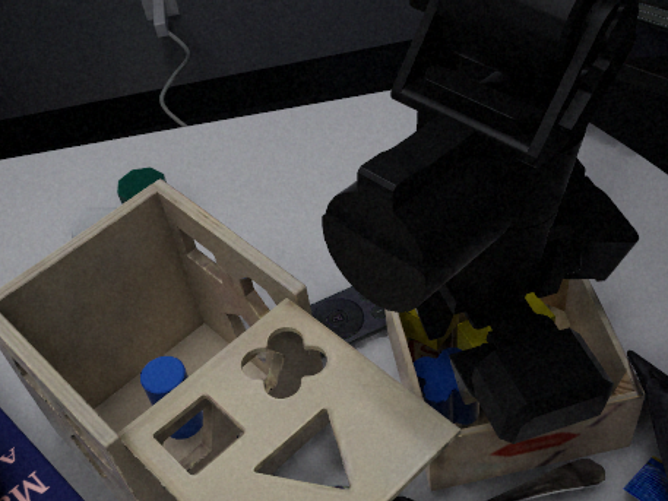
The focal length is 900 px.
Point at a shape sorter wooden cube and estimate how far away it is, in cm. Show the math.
Location: (113, 291)
Opposite edges: (102, 482), (304, 285)
Size in pixels = sqrt((304 - 102)^2 + (482 - 285)^2) = 282 px
Actual size: about 17.2 cm
Depth = focal length * actual size / size in pixels = 900 * 17.2 / 282 = 54.9 cm
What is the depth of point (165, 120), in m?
2.084
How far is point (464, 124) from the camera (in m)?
0.369
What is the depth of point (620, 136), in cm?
189.1
